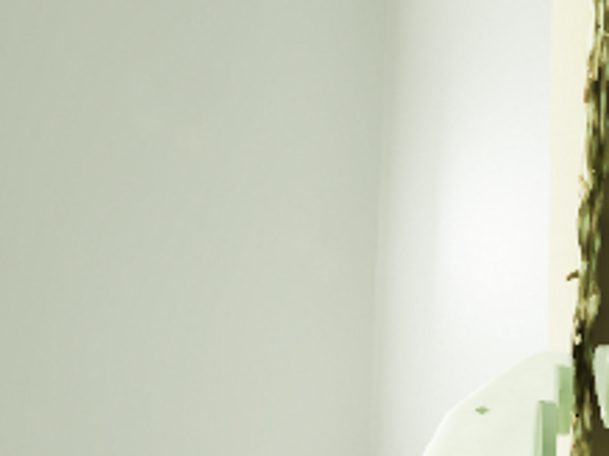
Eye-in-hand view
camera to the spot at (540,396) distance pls 6.2 centimeters
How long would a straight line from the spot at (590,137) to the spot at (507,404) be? 3.5 centimeters
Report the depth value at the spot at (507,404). 6.1 centimeters
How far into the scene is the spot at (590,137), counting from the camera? 6.0 centimeters
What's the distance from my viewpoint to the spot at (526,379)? 6.6 centimeters
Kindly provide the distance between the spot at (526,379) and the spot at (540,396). 0.4 centimeters
